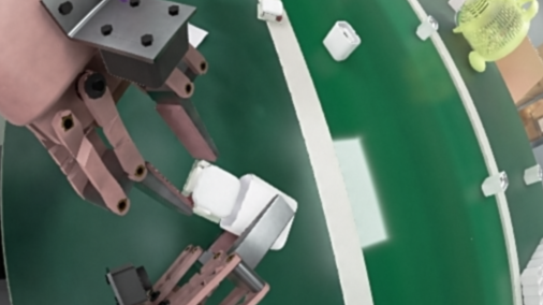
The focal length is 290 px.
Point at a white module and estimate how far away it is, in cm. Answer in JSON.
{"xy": [215, 184], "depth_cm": 20.1}
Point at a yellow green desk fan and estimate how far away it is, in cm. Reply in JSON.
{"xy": [472, 30], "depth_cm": 52.2}
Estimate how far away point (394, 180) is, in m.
0.383
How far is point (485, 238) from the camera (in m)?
0.420
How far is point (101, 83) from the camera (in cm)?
9.8
